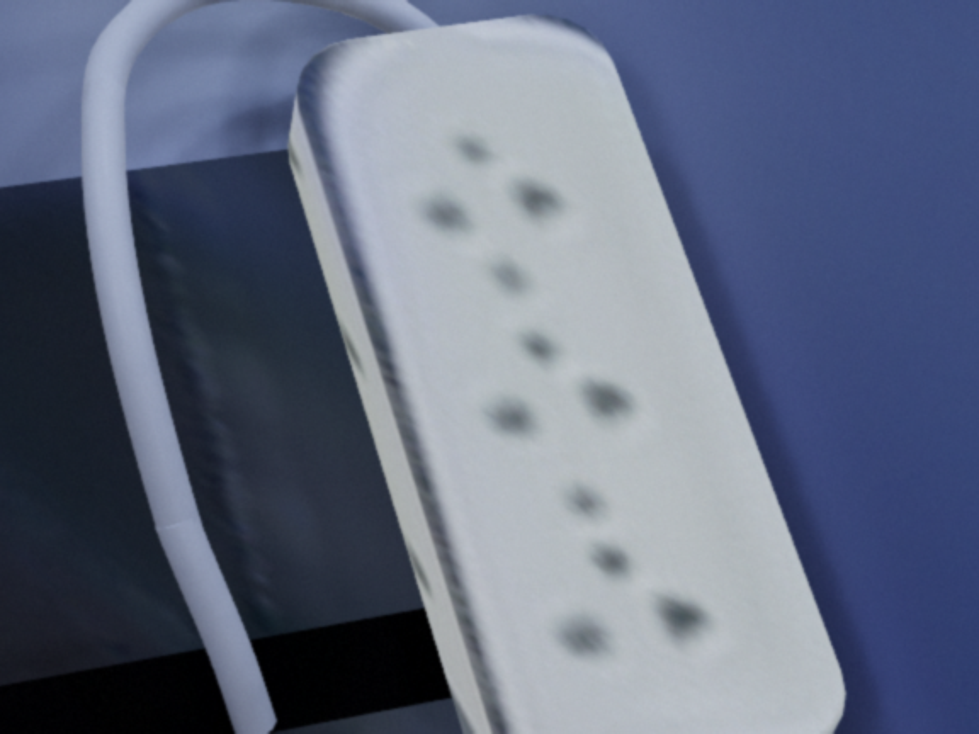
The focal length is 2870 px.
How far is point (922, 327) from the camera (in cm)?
52.2
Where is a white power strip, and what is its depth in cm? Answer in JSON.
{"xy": [651, 563], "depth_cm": 45.9}
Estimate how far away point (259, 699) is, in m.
0.451
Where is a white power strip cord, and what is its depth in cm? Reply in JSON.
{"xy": [135, 355], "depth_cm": 43.3}
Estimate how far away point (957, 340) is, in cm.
52.2
